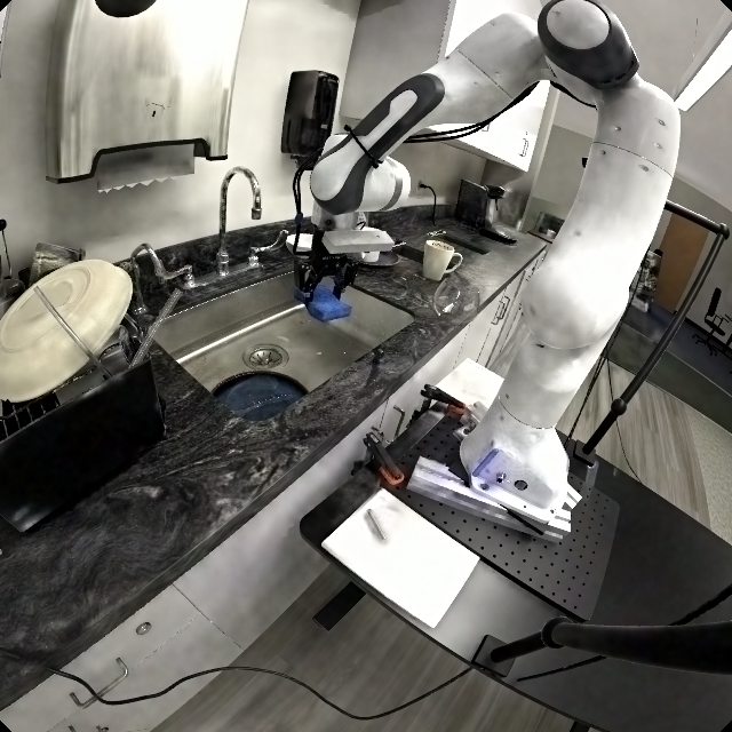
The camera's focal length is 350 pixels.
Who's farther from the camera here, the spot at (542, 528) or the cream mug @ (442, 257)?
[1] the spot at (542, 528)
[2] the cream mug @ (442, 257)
[2] the cream mug @ (442, 257)
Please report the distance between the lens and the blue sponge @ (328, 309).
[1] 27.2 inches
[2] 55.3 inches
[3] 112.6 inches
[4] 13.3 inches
[1] 27.2 inches
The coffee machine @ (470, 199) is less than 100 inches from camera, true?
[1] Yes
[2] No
[1] Yes
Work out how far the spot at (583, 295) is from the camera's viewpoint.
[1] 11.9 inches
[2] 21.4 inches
[1] 11.9 inches
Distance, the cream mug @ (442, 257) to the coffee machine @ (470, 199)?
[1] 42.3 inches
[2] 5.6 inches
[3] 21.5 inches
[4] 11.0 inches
[1] 42.3 inches
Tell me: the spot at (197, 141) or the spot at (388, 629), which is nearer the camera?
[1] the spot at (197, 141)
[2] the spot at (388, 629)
[1] the spot at (197, 141)
